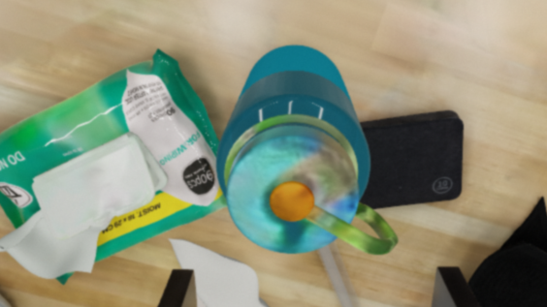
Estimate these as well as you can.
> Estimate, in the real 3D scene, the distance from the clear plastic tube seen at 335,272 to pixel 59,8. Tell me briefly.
Roughly 0.371 meters in a straight line.
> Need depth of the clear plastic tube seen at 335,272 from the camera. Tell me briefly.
I'd say 0.486 meters.
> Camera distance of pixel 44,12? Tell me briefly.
0.406 meters.
